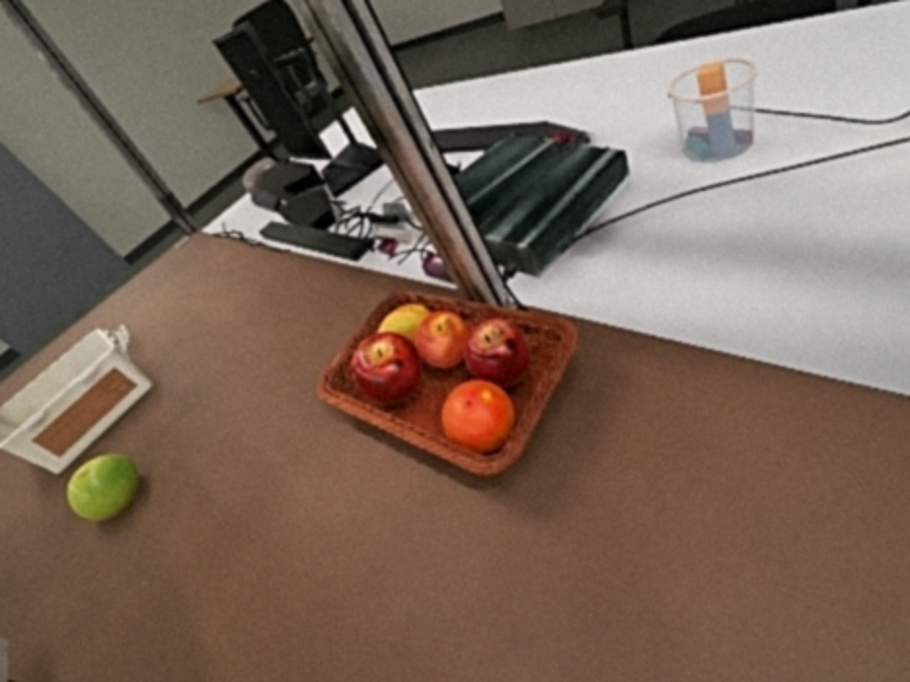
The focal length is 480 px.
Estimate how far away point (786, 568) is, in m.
0.339
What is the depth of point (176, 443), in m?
0.749
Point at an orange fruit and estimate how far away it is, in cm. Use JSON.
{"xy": [484, 425], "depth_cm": 46.4}
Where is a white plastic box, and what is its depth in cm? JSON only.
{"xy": [78, 408], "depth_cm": 83.0}
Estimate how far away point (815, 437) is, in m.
0.389
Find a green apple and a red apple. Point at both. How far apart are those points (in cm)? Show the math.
Green apple: at (117, 474), depth ≈ 67.1 cm
Red apple: at (388, 380), depth ≈ 54.5 cm
Difference across the image ≈ 41.6 cm
Depth difference = 67.1 - 54.5 = 12.6 cm
Straight-line distance = √(difference across the image² + depth difference²) = √(41.6² + 12.6²) = 43.5 cm
